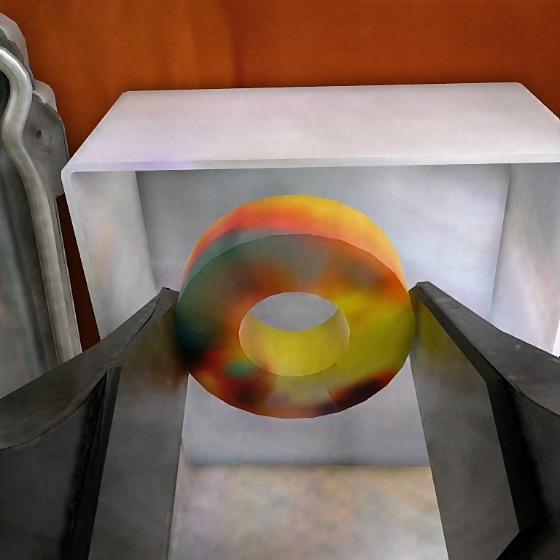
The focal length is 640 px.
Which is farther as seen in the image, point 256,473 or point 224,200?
point 256,473

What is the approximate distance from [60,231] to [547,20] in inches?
5.05

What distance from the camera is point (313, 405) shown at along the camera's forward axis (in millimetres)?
151

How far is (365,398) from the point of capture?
14.9 cm

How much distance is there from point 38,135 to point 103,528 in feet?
0.31

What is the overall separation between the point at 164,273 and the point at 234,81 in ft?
0.20

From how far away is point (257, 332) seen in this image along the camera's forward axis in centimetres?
15.2

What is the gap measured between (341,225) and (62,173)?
5.6cm

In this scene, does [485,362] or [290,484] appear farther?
[290,484]

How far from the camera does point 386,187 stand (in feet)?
0.58

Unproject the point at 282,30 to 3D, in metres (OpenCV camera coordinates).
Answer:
(0.001, -0.061, 0.157)

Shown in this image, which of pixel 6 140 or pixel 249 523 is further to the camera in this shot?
pixel 249 523

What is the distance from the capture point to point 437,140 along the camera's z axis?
129 millimetres

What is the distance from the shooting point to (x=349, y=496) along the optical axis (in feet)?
0.73

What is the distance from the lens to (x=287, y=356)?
0.494ft

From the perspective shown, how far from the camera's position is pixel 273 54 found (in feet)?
0.53

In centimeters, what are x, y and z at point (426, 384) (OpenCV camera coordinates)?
(3.0, 2.1, 13.0)
